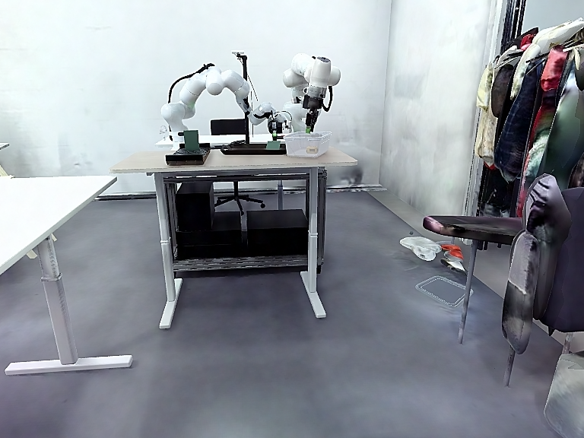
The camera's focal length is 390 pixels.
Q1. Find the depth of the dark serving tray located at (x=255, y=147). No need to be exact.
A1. about 2.4 metres

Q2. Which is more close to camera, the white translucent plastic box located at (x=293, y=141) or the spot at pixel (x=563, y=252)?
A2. the spot at pixel (x=563, y=252)

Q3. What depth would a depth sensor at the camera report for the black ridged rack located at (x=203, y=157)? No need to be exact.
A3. about 1.9 metres

